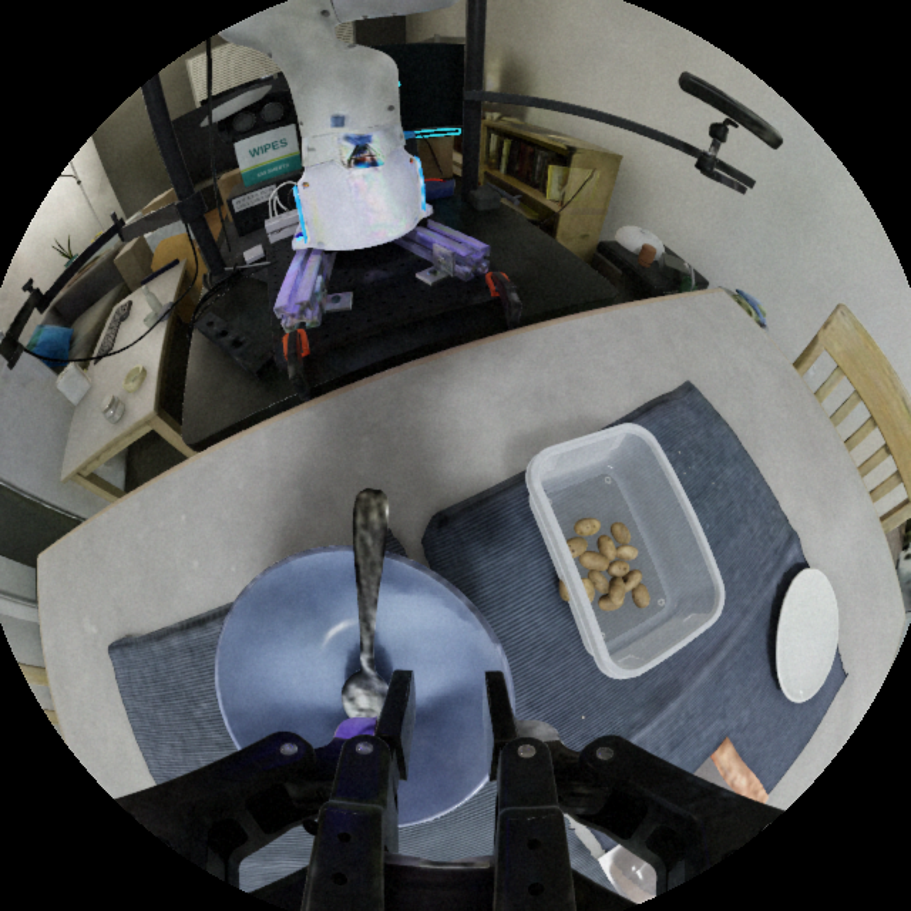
How big is the gap between the gripper tips and the white plate @ (796, 619), in mm? Answer: 351 mm
Sideways move to line up with the grey spoon @ (366, 520), please. I need it in mm. Answer: 38 mm left
does the gripper's pointing line pass within 40 mm of pixel (557, 605)
(Y/N) Answer: N
Pixel (434, 711) and pixel (305, 192), which one is more close to the robot fingers? Answer: Pixel (434, 711)
Wrist camera view: which way, up or down, to aim the gripper at the grey spoon @ (366, 520)? Answer: Up
Approach-axis distance from fingertips to the grey spoon @ (366, 520), please. I need it in mm. Answer: 42 mm
